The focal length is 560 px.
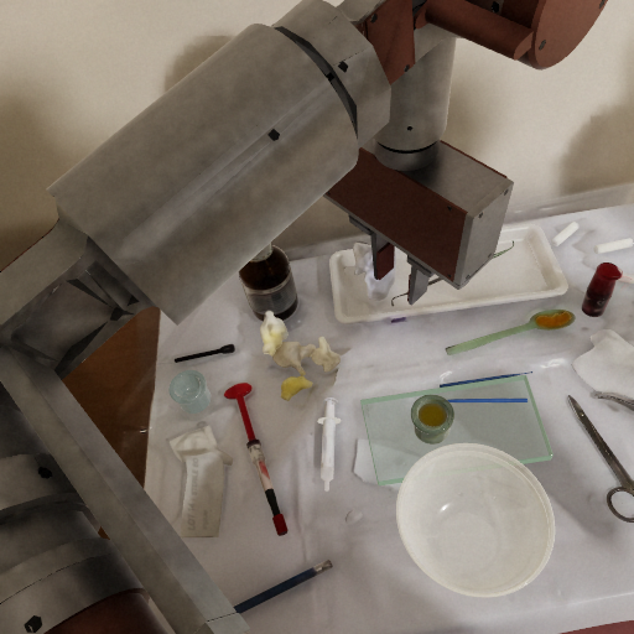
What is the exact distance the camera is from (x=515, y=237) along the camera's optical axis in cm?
62.7

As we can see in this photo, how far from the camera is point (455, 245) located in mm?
391

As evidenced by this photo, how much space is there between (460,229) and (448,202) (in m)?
0.02

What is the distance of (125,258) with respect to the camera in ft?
0.63

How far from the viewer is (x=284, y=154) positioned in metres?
0.21

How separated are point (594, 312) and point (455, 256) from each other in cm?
23.2

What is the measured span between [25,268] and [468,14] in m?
0.21

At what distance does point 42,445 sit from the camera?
0.20 metres

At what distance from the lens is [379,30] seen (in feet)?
0.77

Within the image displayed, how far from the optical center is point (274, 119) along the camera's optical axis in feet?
0.67

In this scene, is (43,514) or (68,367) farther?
(68,367)

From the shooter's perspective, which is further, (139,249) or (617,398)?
(617,398)

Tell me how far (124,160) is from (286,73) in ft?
0.22

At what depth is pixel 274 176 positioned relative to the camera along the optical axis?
209 mm

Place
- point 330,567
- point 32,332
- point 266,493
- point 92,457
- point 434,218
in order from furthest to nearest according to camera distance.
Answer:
1. point 266,493
2. point 330,567
3. point 434,218
4. point 32,332
5. point 92,457

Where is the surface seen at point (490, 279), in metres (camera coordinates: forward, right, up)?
(0.600, 0.187, 0.041)

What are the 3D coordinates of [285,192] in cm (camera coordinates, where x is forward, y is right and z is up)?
(21.5, -1.2, 4.8)
